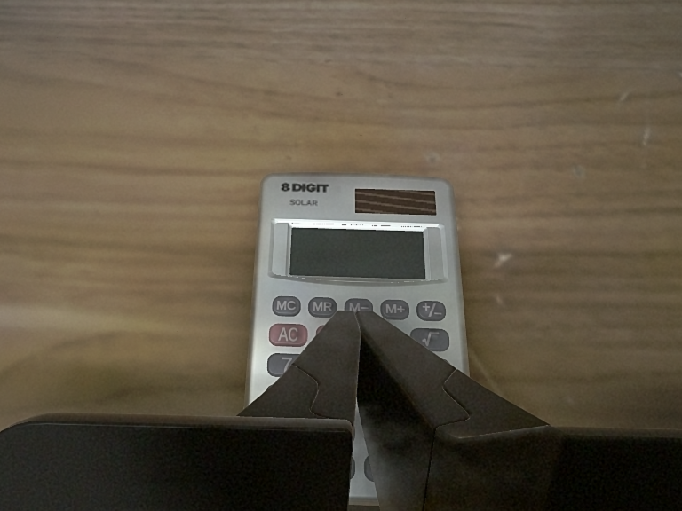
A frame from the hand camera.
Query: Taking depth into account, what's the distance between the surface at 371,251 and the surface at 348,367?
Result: 60 mm
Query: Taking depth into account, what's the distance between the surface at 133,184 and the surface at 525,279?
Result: 120 mm
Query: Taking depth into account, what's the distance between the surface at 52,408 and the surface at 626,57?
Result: 211 mm
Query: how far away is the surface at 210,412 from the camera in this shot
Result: 118 mm
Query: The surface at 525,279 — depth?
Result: 137 mm
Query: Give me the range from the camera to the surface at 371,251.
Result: 129 mm
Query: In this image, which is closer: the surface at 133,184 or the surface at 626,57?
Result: The surface at 133,184
